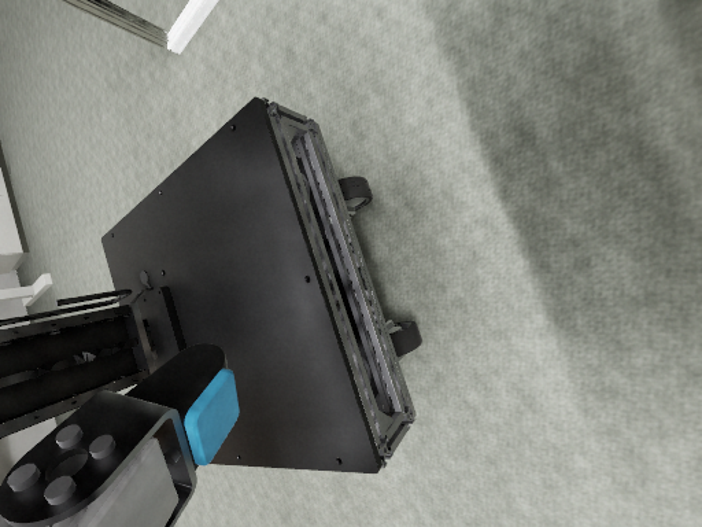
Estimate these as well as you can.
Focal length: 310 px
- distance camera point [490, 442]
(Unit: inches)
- 26.4 inches
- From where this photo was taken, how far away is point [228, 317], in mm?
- 505 millimeters
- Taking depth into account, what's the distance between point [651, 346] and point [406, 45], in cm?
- 72.7 centimeters
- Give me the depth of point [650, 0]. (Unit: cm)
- 47.3 centimeters
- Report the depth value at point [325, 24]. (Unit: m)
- 0.763 meters
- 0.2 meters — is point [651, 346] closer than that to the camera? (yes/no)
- no
